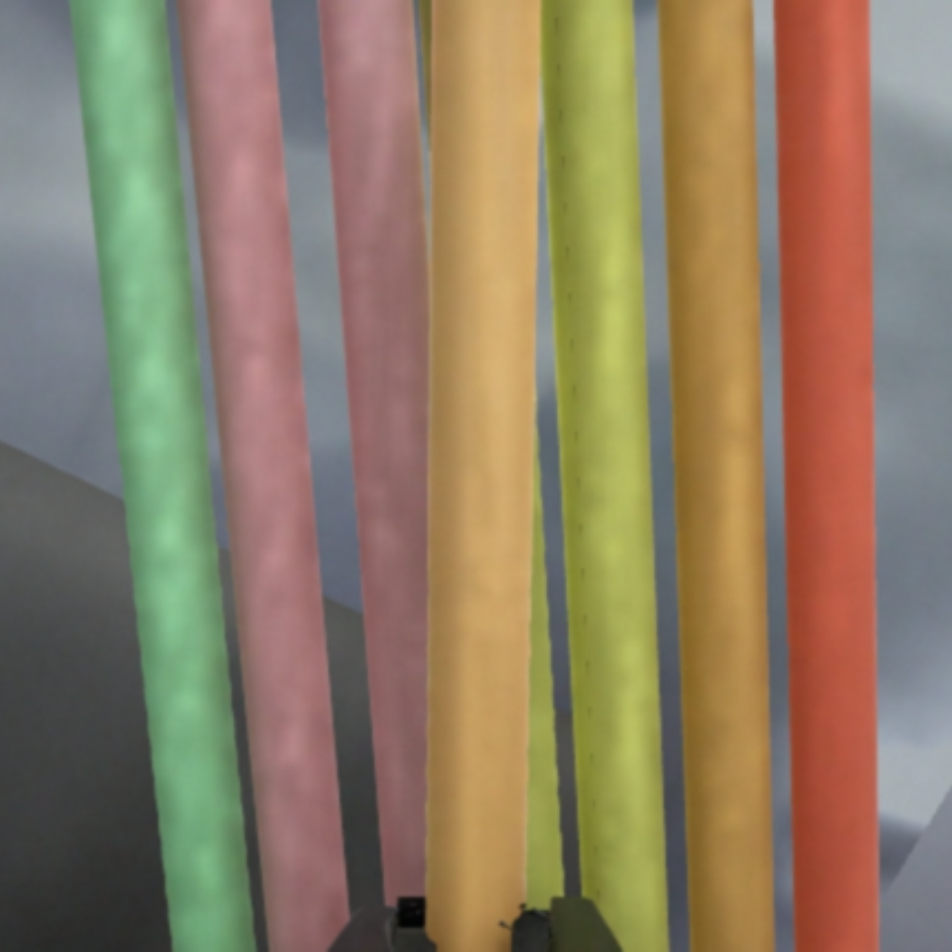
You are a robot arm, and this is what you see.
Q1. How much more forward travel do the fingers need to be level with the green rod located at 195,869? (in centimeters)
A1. Around 0.9 cm forward.

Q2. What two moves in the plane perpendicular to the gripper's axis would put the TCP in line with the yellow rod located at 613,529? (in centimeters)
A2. You'd move 0.8 cm to the right and 2.4 cm up.

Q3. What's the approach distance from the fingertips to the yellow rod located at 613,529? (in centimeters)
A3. About 1.6 cm, forward only.

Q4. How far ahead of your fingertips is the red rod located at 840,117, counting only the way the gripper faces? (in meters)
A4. Roughly 0.023 m ahead of the tips.

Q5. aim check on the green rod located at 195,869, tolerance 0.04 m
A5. Yep.

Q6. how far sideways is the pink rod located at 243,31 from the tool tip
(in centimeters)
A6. About 1.5 cm to the left, I think.

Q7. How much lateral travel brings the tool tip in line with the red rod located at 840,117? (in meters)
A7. Something like 0.022 m to the right.

